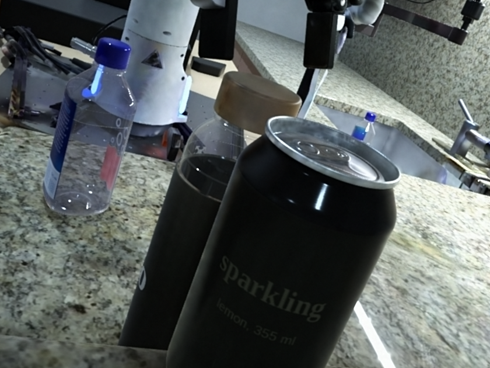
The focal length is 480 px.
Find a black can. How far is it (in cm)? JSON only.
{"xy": [238, 356], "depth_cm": 17.5}
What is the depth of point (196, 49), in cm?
174.1
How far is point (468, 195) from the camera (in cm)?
108.9
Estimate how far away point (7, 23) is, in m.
1.153
